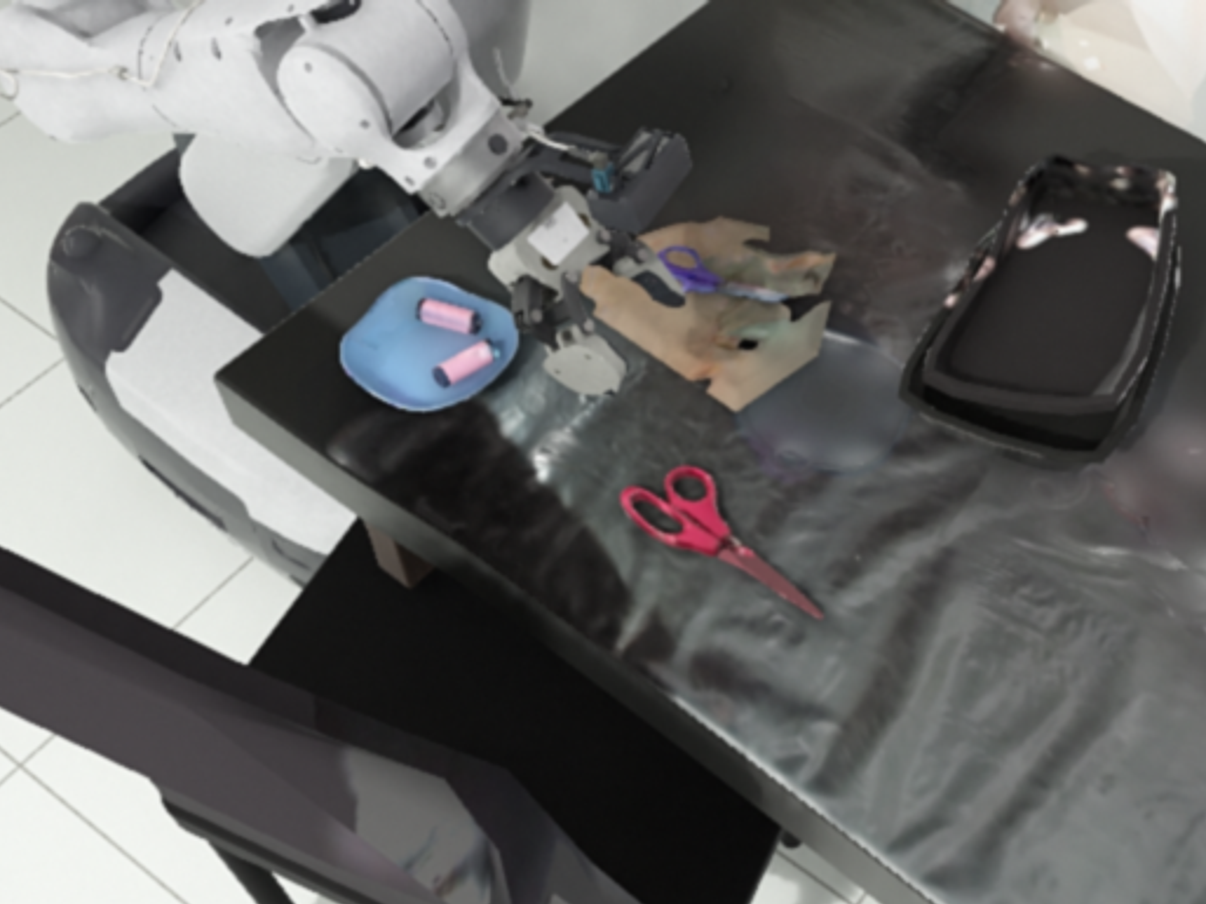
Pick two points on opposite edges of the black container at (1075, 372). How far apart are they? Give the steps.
True span ≈ 18.3 cm
Edge pixels: (973, 252), (1158, 364)
Span in the image = √((1158 − 973)² + (364 − 252)²) = 216 px
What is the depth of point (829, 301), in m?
1.22
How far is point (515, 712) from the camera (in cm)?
132.8
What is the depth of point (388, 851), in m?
0.72
